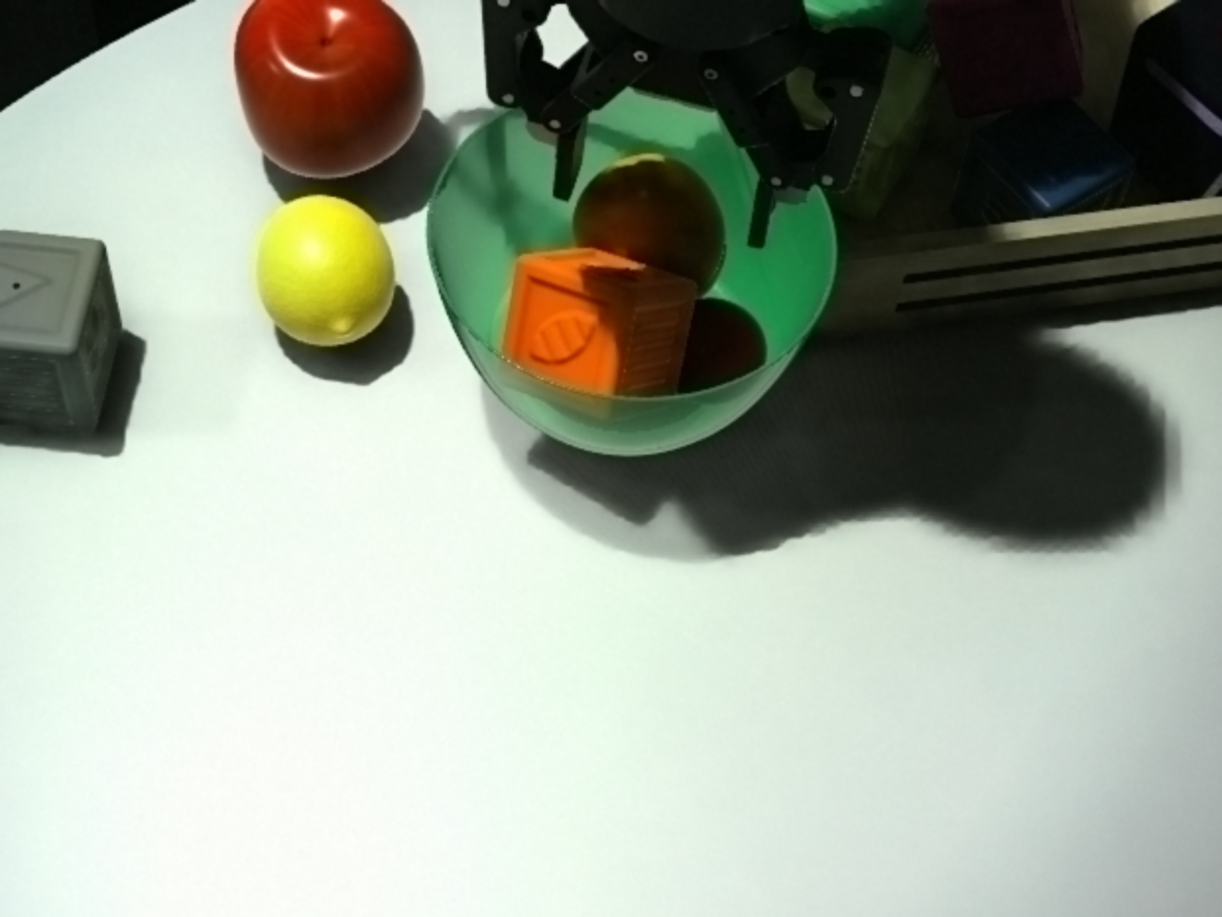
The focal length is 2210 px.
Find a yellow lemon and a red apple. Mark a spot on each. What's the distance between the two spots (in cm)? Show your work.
Yellow lemon: at (327, 252), depth ~ 83.4 cm
Red apple: at (329, 101), depth ~ 86.1 cm
Gap across the image ~ 6.2 cm
Depth gap = 86.1 - 83.4 = 2.7 cm
Distance = sqrt(gap across the image**2 + depth gap**2) = sqrt(6.2**2 + 2.7**2) = 6.8 cm
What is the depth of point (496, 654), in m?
0.807
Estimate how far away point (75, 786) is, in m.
0.760
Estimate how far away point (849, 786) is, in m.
0.793
